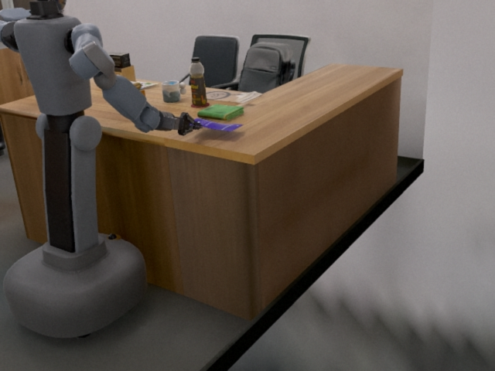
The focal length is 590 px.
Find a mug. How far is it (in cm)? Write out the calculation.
Position in the image: (168, 89)
Edge pixels: (162, 91), (186, 91)
Size in the image = 186 - 162 = 24 px
Real size: about 12.5 cm
Depth = focal length * real size / size in the image = 590 * 12.5 / 24 = 307.3 cm
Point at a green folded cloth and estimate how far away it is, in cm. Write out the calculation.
Position in the image: (227, 115)
Edge pixels: (199, 110), (241, 114)
Size in the image = sqrt((241 - 199)^2 + (114 - 110)^2) = 42 px
Real size: about 19.2 cm
Depth = focal length * real size / size in the image = 590 * 19.2 / 42 = 269.7 cm
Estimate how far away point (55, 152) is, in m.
2.447
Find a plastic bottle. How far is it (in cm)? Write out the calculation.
Position in the image: (195, 79)
Edge pixels: (195, 61), (200, 105)
Size in the image = sqrt((200 - 195)^2 + (105 - 61)^2) = 44 px
Real size: about 21.3 cm
Depth = focal length * real size / size in the image = 590 * 21.3 / 44 = 285.6 cm
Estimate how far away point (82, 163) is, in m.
2.443
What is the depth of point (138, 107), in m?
2.102
